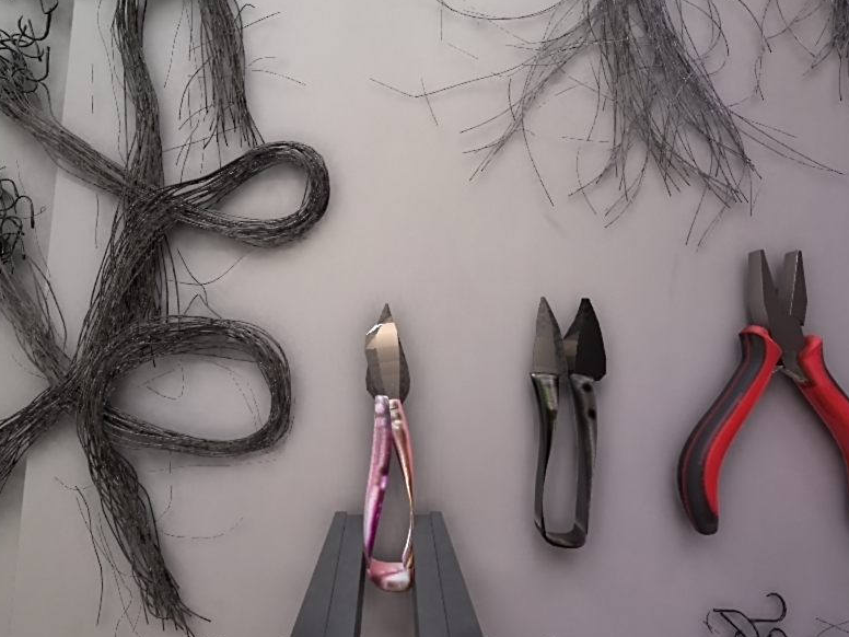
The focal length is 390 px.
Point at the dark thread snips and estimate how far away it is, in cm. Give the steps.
Pixel: (586, 338)
Edge pixels: (548, 543), (573, 320)
Size in pixels = √((573 - 548)² + (543 - 320)²) = 224 px
True size ≈ 9.2 cm
Distance from the camera = focal length × true size / size in pixels = 390 × 9.2 / 224 = 16.0 cm
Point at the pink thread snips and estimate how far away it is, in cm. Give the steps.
Pixel: (396, 382)
Edge pixels: (386, 303), (389, 592)
Size in pixels = √((389 - 386)² + (592 - 303)²) = 289 px
True size ≈ 10.6 cm
Distance from the camera = focal length × true size / size in pixels = 390 × 10.6 / 289 = 14.3 cm
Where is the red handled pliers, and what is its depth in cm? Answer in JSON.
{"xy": [697, 465], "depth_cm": 15.7}
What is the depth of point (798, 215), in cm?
17.7
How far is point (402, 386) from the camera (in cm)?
15.5
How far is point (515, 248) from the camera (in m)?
0.176
